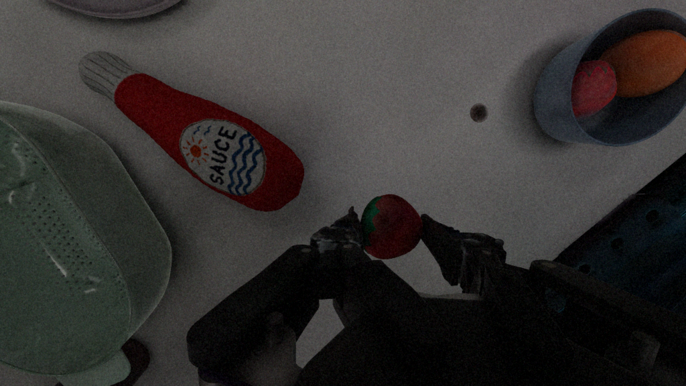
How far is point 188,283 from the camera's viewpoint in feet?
1.064

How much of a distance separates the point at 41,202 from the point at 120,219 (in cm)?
15.9

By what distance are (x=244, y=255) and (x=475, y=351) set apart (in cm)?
30.2

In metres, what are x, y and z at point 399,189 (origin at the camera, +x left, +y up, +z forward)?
(-0.068, 0.004, 0.295)

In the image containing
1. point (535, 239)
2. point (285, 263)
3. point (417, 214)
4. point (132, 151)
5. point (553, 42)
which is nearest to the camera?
point (285, 263)

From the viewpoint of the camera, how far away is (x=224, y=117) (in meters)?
0.221

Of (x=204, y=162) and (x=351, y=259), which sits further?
(x=204, y=162)

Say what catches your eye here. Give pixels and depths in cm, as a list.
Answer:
- red green toy [388, 238]: 15.8 cm
- green colander [46, 317]: 27.5 cm
- plush ketchup bottle [213, 148]: 21.1 cm

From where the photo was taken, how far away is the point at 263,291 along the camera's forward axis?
0.247 ft

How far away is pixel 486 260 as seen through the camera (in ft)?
0.342

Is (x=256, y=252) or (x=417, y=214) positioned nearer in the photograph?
(x=417, y=214)

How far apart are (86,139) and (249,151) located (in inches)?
6.49

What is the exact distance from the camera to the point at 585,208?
0.299 m

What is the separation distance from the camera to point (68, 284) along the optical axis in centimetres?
30.0

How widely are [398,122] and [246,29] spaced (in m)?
0.187

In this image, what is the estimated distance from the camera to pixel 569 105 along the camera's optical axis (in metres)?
0.220

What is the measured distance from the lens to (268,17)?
0.839 feet

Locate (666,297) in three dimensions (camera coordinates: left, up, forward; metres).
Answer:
(-0.302, -0.098, 0.231)
